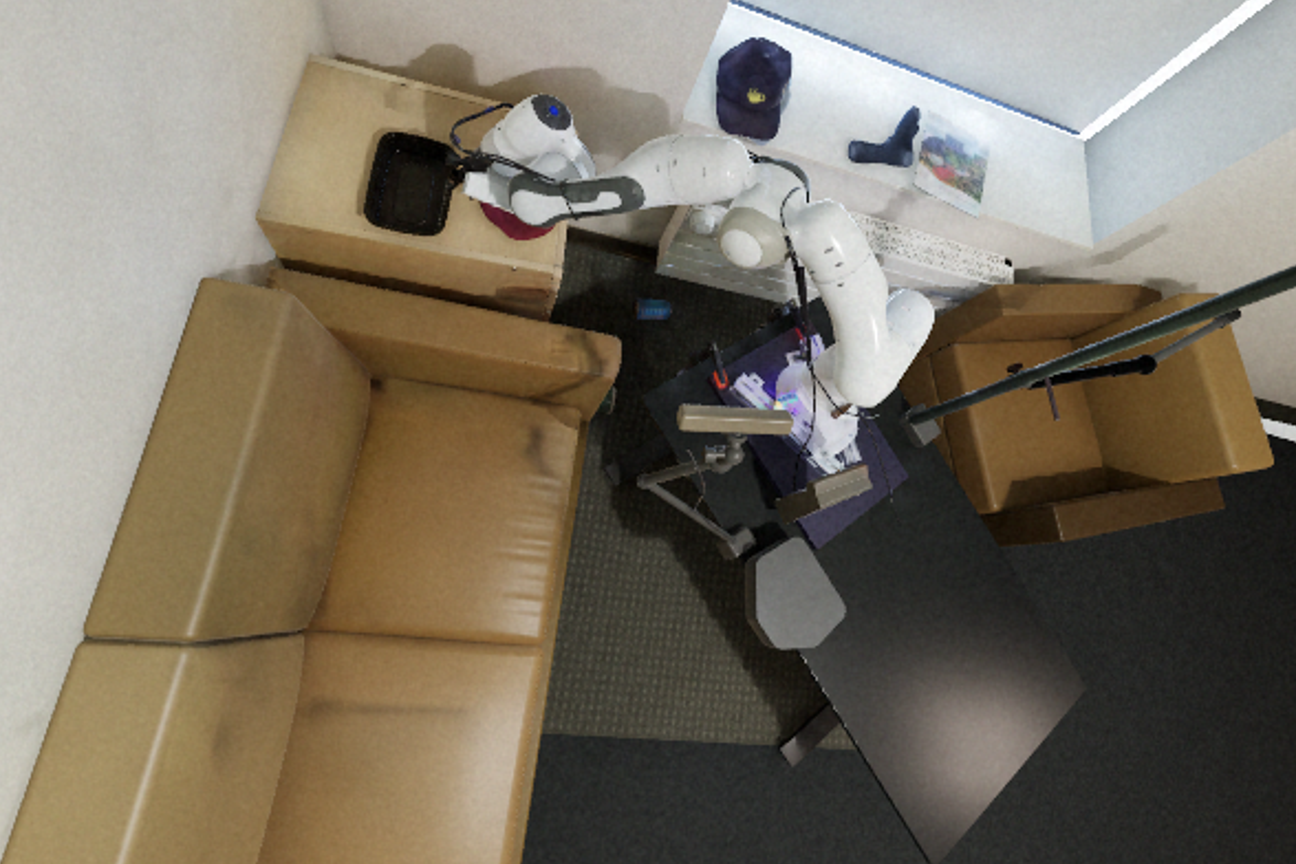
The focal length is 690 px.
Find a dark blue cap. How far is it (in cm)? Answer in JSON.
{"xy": [750, 93], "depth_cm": 166.7}
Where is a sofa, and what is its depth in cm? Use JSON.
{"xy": [342, 633], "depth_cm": 147.9}
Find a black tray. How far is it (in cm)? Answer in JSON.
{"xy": [417, 159], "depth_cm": 145.8}
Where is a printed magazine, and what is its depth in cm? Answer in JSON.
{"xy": [942, 177], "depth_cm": 193.8}
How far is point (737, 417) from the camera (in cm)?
101.1
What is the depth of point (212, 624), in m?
1.06
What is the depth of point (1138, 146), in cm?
200.4
